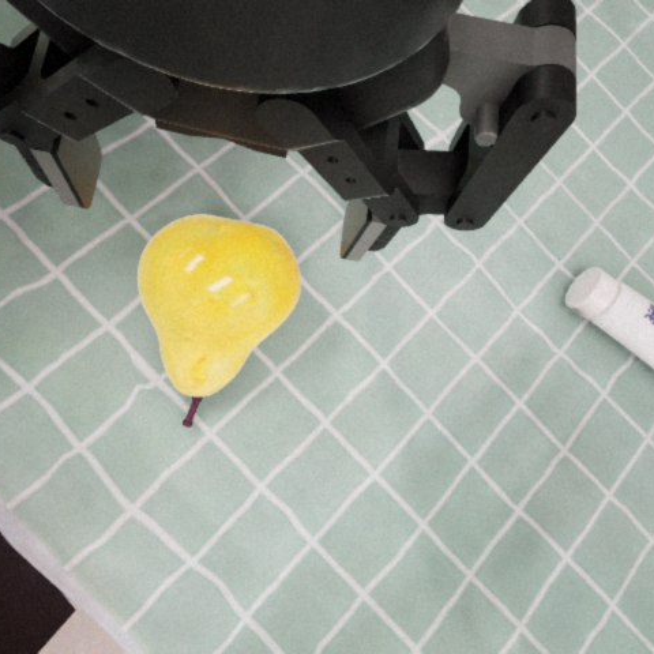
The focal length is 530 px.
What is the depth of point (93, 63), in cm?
9.5
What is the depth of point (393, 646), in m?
0.277
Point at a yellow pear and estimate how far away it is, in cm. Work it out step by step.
Location: (200, 304)
Opposite edges: (143, 251), (253, 348)
Size in pixels = √((253 - 143)² + (348 - 251)²) = 147 px
Actual size ≈ 6.7 cm
Distance from the camera = focal length · actual size / size in pixels = 530 · 6.7 / 147 = 24.2 cm
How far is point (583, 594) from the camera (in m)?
0.310
